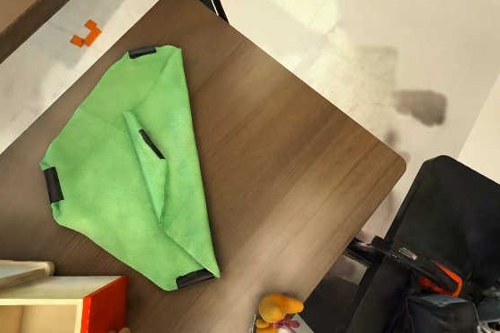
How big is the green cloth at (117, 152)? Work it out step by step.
Real span: about 28.6 cm
Edges: (104, 74), (139, 272)
Span in the image = sqrt((139 - 104)^2 + (272 - 74)^2) = 201 px
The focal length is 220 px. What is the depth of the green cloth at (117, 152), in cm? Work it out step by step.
Depth = focal length * real span / span in the image = 220 * 28.6 / 201 = 31.3 cm
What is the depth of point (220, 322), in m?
0.279
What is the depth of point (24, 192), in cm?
30.0
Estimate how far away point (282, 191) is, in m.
0.301
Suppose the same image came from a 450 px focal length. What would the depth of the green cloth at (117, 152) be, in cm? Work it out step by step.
Depth = focal length * real span / span in the image = 450 * 28.6 / 201 = 64.0 cm
